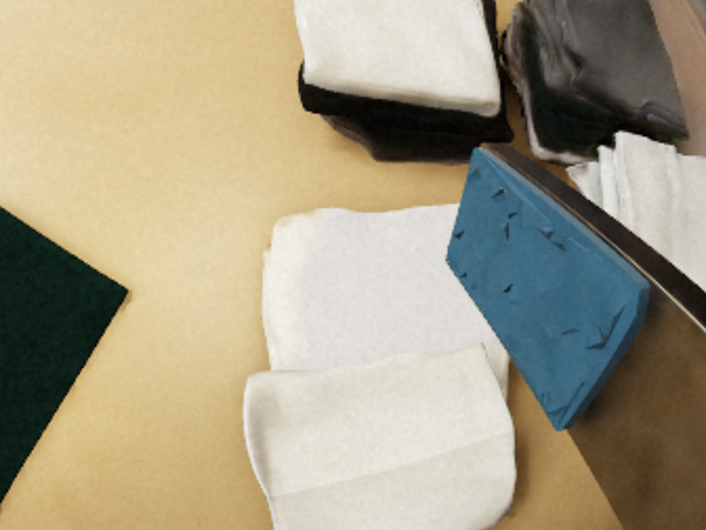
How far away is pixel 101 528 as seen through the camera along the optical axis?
0.853 feet

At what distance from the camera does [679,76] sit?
460 mm

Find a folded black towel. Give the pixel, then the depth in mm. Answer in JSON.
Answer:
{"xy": [345, 106], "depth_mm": 329}

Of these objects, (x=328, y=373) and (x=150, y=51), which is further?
(x=150, y=51)

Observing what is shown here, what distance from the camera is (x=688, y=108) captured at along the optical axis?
45.6cm

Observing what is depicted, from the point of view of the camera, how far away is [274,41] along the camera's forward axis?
1.275 feet

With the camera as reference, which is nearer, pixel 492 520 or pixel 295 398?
pixel 295 398

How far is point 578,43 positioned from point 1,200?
19.34 inches

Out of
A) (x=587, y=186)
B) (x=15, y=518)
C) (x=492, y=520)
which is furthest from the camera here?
(x=587, y=186)

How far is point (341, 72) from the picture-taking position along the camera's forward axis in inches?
11.99

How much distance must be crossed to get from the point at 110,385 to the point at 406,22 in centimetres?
34.0

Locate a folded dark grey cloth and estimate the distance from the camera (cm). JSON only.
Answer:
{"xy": [599, 32], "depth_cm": 36.5}

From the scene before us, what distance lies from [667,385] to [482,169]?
4.4cm

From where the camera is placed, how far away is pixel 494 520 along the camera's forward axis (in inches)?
12.20

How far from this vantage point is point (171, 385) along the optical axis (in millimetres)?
298

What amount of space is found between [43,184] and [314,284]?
0.217 m

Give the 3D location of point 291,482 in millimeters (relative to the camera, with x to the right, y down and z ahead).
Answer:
(-30, 130, 266)

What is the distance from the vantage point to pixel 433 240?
1.107 feet

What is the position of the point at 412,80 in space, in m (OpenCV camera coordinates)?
(0.045, -0.125, 0.316)
